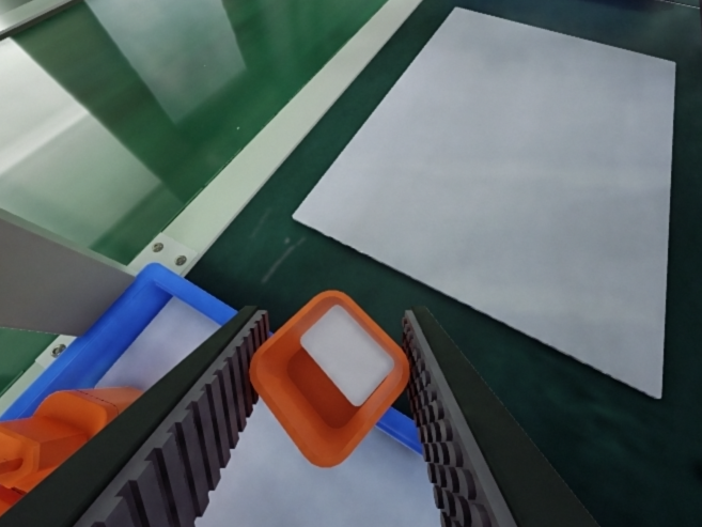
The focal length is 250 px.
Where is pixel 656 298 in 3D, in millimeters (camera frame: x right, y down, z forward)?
(217, 25, 172)

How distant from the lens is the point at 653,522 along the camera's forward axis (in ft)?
0.423

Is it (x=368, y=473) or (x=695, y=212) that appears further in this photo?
(x=695, y=212)

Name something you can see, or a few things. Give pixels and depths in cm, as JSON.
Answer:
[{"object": "white sheet", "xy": [548, 211], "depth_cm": 20.2}, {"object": "small orange box", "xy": [325, 385], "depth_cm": 8.9}, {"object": "blue tray", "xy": [143, 305], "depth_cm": 15.9}]

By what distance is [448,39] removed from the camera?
305 mm

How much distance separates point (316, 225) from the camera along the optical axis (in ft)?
0.658

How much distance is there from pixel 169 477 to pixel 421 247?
7.04 inches

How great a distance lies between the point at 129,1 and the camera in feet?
1.203

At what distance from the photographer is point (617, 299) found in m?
0.172

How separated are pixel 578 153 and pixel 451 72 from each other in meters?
0.160

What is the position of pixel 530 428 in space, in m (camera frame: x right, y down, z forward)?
(0.107, 0.097, 0.146)

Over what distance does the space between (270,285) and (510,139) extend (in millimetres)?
258

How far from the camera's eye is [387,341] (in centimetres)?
6.6

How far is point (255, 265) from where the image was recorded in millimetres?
191

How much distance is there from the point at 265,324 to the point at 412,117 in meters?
0.256

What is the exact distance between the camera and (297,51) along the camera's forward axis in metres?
0.311

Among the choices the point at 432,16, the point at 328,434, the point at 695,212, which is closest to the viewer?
the point at 328,434

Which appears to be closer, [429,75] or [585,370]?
[585,370]
